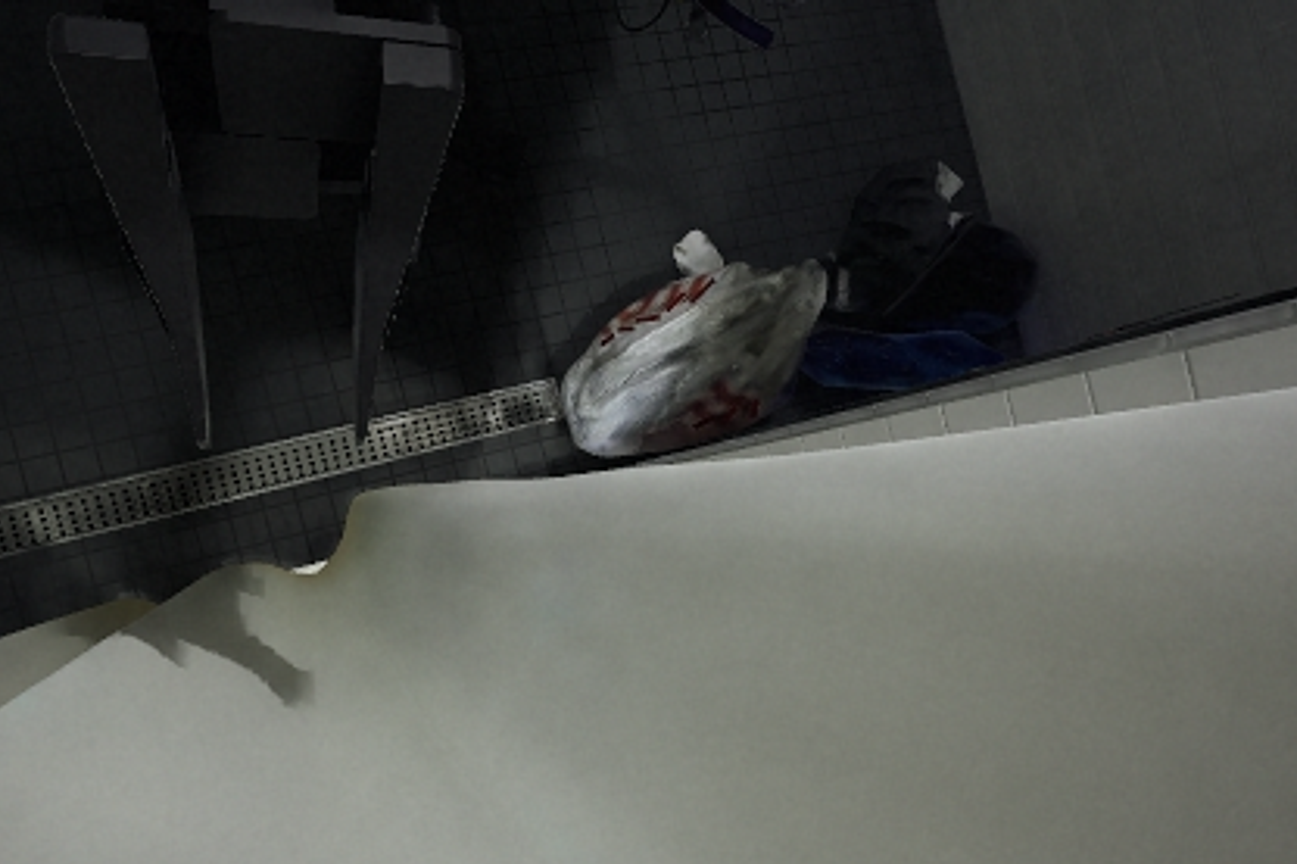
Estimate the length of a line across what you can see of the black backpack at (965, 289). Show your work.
True size ≈ 18.9 cm
Opposite edges: (929, 265), (1011, 320)
Size in the image = √((1011 − 929)² + (320 − 265)²) = 99 px
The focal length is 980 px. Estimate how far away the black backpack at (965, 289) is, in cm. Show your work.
Distance from the camera = focal length × true size / size in the image = 980 × 18.9 / 99 = 187.1 cm
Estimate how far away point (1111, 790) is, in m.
0.121
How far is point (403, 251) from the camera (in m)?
0.286
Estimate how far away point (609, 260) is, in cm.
172.2
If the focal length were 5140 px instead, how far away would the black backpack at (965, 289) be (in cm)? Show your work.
Distance from the camera = focal length × true size / size in the image = 5140 × 18.9 / 99 = 981.3 cm
